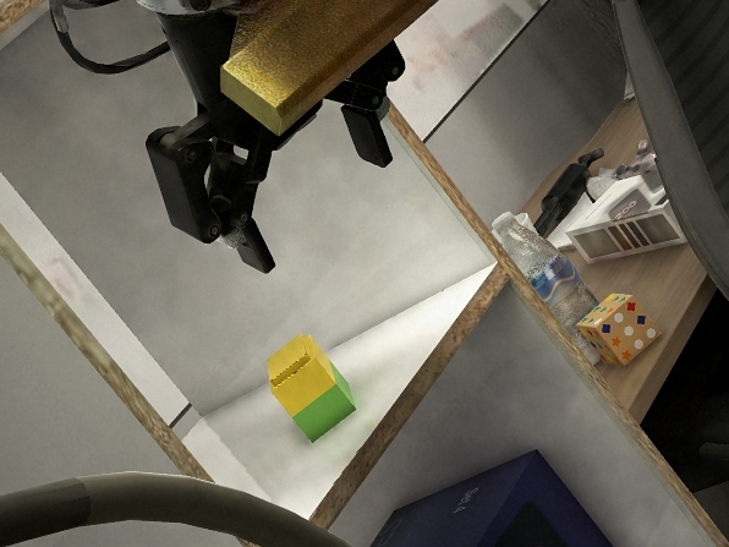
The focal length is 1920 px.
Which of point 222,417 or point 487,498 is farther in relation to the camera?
point 222,417

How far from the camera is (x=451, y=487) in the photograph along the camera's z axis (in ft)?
4.189

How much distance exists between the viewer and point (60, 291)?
7.730 feet

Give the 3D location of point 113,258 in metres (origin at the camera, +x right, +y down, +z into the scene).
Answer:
(-0.172, -0.010, 1.310)

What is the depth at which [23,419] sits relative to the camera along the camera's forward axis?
964mm

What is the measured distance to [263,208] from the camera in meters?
1.225

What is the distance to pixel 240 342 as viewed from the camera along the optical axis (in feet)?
4.260

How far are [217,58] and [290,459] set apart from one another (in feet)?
0.915

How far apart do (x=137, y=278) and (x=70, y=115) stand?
125 mm

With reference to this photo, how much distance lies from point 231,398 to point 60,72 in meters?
0.257

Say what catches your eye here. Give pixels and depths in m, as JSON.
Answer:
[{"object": "green block", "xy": [335, 397], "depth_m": 1.092}, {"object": "patterned cube", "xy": [623, 335], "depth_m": 2.080}]

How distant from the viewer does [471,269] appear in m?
1.177

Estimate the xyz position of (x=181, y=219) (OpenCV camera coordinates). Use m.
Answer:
(-0.092, -0.027, 0.965)

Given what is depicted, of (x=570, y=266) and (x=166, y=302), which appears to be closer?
(x=166, y=302)

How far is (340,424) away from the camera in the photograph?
3.579 feet

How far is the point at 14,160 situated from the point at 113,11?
16.1 cm

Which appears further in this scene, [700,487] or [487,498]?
[700,487]

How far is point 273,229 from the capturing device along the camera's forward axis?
1.231 meters
